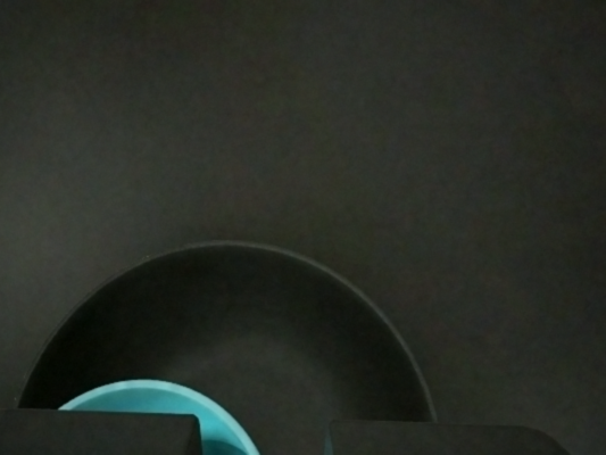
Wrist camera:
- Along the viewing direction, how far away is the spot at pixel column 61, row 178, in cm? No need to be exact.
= 34
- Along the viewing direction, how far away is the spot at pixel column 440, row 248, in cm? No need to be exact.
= 31
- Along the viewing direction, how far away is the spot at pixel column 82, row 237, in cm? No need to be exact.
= 33
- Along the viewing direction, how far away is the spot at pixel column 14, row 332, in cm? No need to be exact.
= 31
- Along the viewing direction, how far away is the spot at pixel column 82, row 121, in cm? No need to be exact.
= 35
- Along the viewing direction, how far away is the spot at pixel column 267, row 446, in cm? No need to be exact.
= 27
